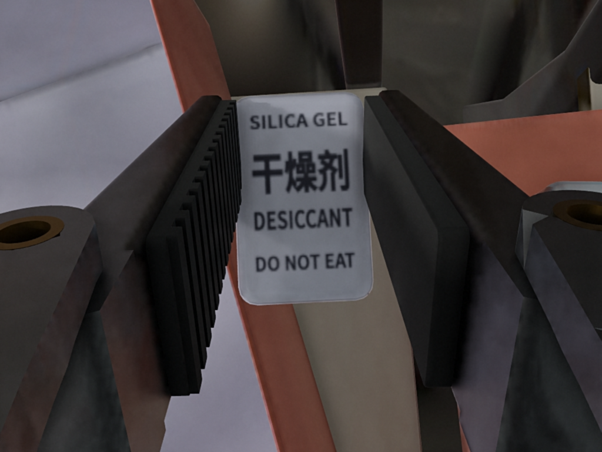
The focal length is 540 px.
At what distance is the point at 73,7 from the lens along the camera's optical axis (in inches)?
10.65

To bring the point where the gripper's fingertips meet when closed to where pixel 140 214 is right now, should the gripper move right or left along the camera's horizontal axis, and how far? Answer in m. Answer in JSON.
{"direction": "left", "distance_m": 0.017}

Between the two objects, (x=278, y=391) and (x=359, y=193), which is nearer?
(x=359, y=193)

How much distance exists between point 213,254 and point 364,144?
0.048 meters

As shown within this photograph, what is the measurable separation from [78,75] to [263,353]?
0.228m

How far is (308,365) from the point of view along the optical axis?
0.278 meters

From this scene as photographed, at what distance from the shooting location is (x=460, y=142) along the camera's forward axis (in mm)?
76

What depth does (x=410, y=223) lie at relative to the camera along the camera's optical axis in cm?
6.7

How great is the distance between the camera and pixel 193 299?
6.1cm

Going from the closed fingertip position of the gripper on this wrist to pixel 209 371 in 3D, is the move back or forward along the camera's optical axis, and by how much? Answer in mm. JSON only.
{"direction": "forward", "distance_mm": 176}

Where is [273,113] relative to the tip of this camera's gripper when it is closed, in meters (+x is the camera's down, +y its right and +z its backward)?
(-0.008, -0.006, -0.003)

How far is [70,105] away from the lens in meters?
0.323

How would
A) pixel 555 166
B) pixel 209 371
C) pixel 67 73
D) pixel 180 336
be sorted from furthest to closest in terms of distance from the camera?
pixel 67 73 > pixel 209 371 > pixel 555 166 > pixel 180 336

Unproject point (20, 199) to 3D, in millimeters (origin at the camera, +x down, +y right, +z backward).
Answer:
(-16, -165, -318)

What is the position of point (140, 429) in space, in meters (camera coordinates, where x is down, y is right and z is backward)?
(0.019, -0.015, -0.049)

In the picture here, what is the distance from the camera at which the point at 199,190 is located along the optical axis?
0.066 m

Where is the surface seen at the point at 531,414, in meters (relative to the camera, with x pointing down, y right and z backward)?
(0.015, 0.019, -0.044)

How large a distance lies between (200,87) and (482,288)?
0.201 m

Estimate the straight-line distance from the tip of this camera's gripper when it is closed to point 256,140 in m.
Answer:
0.010

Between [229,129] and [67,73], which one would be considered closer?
[229,129]

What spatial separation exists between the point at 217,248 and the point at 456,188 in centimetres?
3.5

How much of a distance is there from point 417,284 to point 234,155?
0.052 metres

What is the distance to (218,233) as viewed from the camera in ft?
0.266

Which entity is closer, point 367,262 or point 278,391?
point 367,262

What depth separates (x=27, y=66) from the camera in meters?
0.305

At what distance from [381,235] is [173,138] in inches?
1.46

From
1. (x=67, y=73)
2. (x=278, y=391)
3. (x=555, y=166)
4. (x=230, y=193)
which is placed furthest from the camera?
(x=67, y=73)
